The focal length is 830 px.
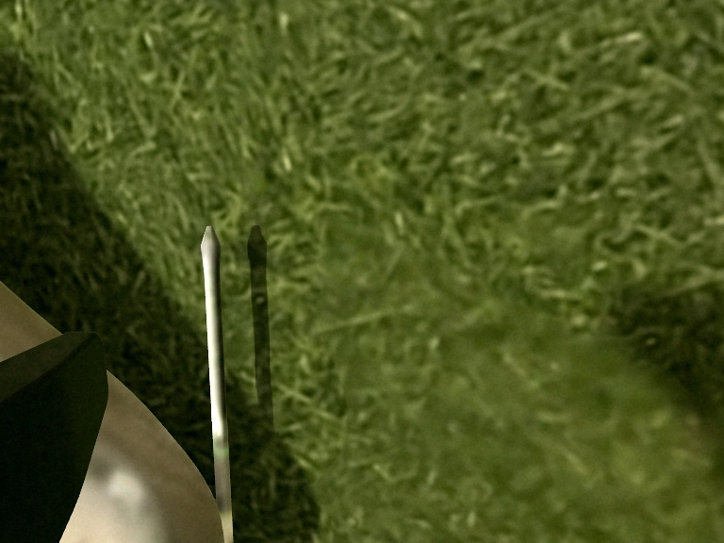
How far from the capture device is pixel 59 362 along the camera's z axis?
0.10 m

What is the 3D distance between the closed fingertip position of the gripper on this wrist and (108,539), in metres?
0.11

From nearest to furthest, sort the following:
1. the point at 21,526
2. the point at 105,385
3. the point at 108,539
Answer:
1. the point at 21,526
2. the point at 105,385
3. the point at 108,539

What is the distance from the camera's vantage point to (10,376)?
0.298ft

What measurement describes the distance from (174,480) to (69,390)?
0.345 ft

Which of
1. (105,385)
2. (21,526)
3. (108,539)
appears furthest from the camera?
(108,539)

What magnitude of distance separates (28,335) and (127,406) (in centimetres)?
2.8

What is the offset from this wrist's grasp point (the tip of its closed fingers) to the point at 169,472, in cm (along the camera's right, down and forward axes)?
(-5.5, 3.3, 8.4)

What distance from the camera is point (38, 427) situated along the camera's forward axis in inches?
3.55

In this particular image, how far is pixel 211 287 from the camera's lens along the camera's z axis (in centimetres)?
20.1

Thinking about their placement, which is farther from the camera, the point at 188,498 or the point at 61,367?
the point at 188,498

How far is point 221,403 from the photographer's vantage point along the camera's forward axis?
0.675 ft

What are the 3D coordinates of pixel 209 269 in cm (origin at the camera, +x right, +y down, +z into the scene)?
(-3.7, -0.1, 20.0)

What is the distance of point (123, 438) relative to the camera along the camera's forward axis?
192 mm

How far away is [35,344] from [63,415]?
106 millimetres

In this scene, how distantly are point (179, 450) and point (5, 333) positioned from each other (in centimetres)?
4.9

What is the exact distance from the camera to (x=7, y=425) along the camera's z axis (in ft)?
0.28

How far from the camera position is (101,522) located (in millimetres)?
186

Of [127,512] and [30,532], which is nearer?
[30,532]

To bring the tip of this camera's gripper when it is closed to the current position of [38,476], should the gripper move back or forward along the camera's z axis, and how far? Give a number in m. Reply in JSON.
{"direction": "back", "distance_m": 0.021}

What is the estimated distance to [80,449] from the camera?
10.1cm

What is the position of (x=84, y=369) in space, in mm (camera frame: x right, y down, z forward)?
(-34, 12, 102)

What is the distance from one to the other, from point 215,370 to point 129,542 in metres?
0.04

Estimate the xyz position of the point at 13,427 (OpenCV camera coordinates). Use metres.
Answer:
(-0.036, 0.016, 0.085)
